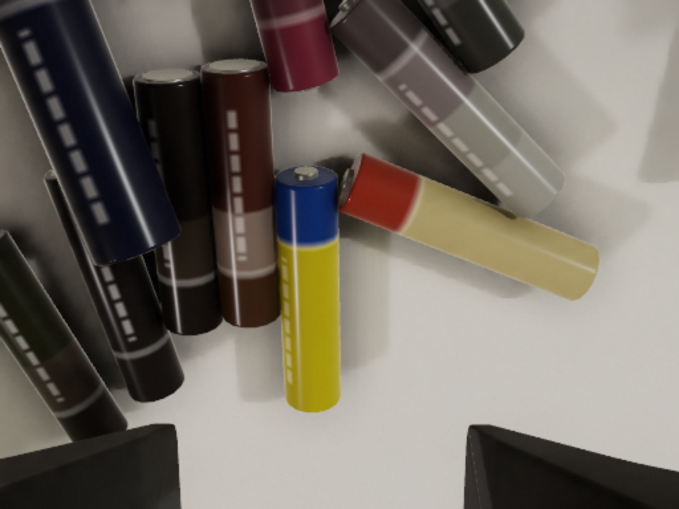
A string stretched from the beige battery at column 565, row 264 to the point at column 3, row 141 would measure 9.4 cm.
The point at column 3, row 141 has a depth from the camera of 13.4 cm.
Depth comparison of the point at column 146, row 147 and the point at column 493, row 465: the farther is the point at column 146, row 147.
